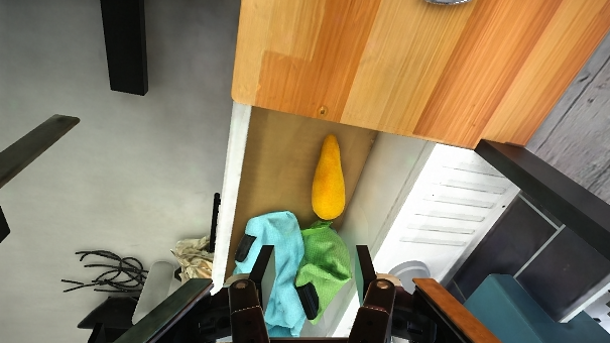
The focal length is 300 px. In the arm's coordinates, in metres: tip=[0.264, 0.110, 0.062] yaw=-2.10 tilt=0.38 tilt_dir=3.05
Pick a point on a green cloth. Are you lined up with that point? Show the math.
Green cloth: at (315, 297)
Where the gripper would land: (292, 137)
Gap right in the picture ≈ 0.010 m
Gap up in the picture ≈ -0.173 m
Picture right, in the arm's axes = (cos(yaw), sin(yaw)) = (cos(-2.10), sin(-2.10)) = (-0.505, -0.863)
Picture up, in the arm's axes = (-sin(yaw), cos(yaw)) = (0.863, -0.505)
Move = gap right · picture right + gap up · picture up = 0.010 · (-0.505, -0.863) + (-0.173) · (0.863, -0.505) = (-0.154, 0.079) m
New position = tip + move = (0.264, 0.110) + (-0.154, 0.079) = (0.110, 0.189) m
Length of the move = √((-0.154)² + 0.079²) = 0.173 m
Lined up (within 0.02 m)? 0.173 ≥ 0.02, so no
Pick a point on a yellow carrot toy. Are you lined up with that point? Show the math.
Yellow carrot toy: at (325, 203)
Where the gripper would land: (292, 137)
Gap right in the picture ≈ 0.030 m
Gap up in the picture ≈ -0.074 m
Picture right, in the arm's axes = (cos(yaw), sin(yaw)) = (cos(-2.10), sin(-2.10)) = (-0.505, -0.863)
Picture up, in the arm's axes = (-sin(yaw), cos(yaw)) = (0.863, -0.505)
Move = gap right · picture right + gap up · picture up = 0.030 · (-0.505, -0.863) + (-0.074) · (0.863, -0.505) = (-0.079, 0.011) m
New position = tip + move = (0.264, 0.110) + (-0.079, 0.011) = (0.185, 0.121) m
Length of the move = √((-0.079)² + 0.011²) = 0.080 m
Lined up (within 0.02 m)? 0.080 ≥ 0.02, so no
